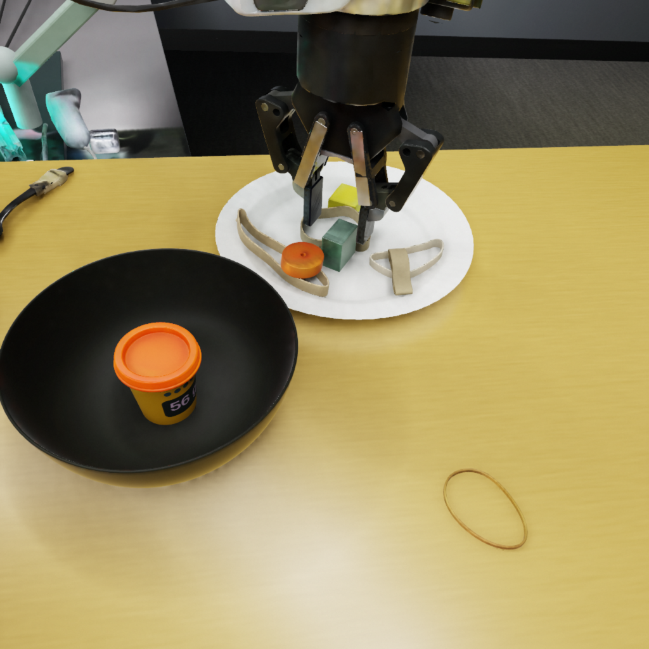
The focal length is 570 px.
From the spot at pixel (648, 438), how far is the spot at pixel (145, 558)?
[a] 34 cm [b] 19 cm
a
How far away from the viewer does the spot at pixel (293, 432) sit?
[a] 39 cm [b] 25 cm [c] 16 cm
a
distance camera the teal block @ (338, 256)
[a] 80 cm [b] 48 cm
b
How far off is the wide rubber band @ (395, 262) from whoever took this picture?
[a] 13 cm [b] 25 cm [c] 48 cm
c
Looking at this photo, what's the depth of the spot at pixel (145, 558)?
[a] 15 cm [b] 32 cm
b
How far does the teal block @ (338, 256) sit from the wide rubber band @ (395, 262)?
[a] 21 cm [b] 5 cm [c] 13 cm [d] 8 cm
b
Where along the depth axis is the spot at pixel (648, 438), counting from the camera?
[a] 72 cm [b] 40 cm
b
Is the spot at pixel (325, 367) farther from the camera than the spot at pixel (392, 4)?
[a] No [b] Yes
b
